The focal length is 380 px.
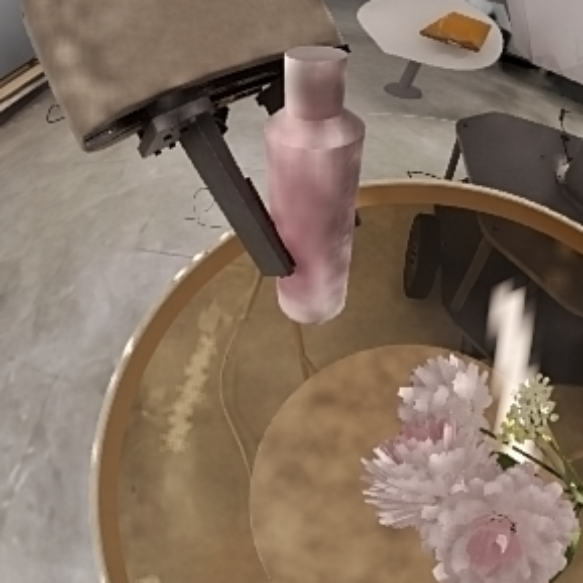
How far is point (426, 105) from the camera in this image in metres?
1.560

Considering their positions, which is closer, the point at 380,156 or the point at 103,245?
the point at 103,245

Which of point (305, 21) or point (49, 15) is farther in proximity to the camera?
point (305, 21)

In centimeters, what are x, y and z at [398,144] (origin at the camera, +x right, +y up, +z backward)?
(38.7, 56.3, -131.8)

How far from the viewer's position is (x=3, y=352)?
82.5cm

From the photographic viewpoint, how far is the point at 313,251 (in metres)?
0.168

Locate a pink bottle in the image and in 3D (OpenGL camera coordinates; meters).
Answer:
[297, 146], at (0.001, 0.051, -0.128)

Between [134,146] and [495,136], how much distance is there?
130.4 cm

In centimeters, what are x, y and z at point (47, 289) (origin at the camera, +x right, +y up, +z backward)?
(-70.9, 1.7, -94.6)

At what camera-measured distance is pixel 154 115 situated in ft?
0.431

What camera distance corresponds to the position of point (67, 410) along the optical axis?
0.729 m

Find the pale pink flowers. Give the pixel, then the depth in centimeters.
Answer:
(525,519), 11.3 centimeters

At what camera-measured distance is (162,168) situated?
125.8 cm

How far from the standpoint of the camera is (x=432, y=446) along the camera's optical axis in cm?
14.8

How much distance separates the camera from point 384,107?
4.992 feet

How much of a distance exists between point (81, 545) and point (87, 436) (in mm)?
231

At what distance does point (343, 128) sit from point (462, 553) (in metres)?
0.175

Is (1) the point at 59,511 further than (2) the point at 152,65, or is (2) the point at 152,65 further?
(1) the point at 59,511
